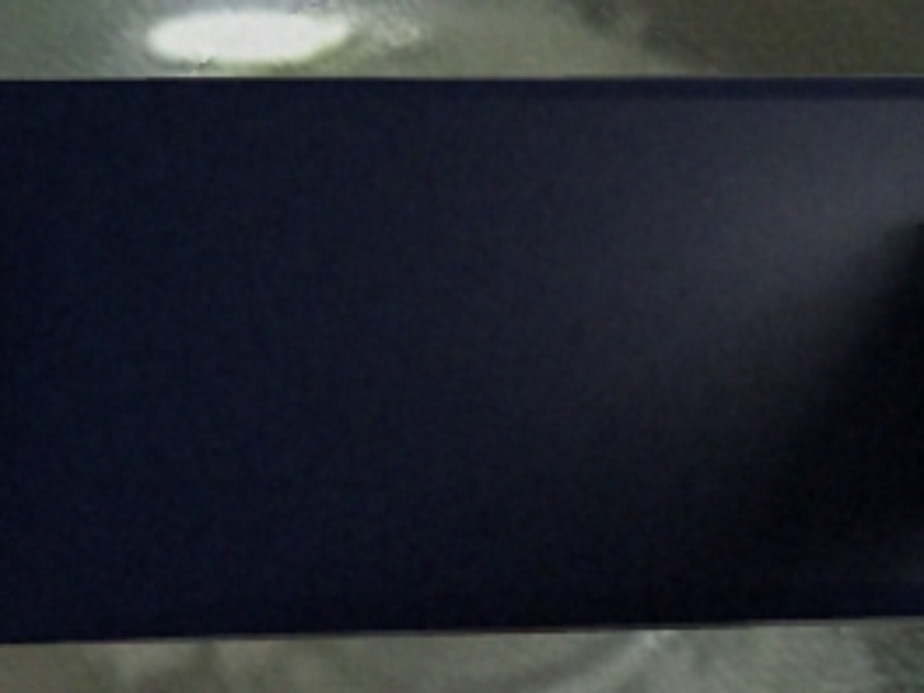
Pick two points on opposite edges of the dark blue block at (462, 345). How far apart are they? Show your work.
True size ~ 3.5 cm
Edge pixels: (459, 77), (466, 636)
Size in the image = sqrt((466 - 459)**2 + (636 - 77)**2) = 559 px
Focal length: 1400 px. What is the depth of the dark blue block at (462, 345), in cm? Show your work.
Depth = focal length * true size / size in the image = 1400 * 3.5 / 559 = 8.8 cm
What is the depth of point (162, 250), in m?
0.087
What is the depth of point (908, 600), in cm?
8.9
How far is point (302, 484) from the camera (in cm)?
8.7
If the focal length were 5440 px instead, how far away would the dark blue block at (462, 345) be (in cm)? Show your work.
Depth = focal length * true size / size in the image = 5440 * 3.5 / 559 = 34.1 cm
